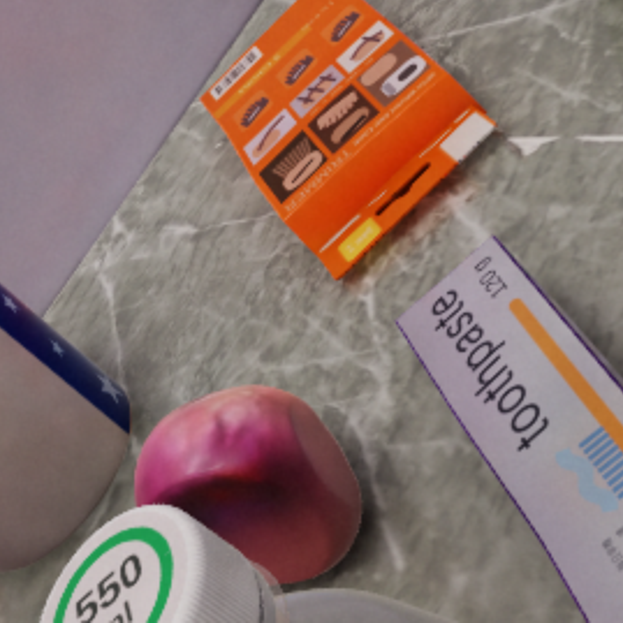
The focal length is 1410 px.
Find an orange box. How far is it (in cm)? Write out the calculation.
Location: (309, 149)
Endpoints: (263, 194), (416, 44)
Size in pixels = sqrt((416 - 263)^2 + (194 - 44)^2) = 214 px
Actual size: about 10.1 cm
Depth = focal length * actual size / size in pixels = 1410 * 10.1 / 214 = 66.5 cm
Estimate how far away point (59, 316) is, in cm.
77.8
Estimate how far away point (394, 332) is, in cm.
57.5
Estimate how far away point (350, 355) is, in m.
0.584
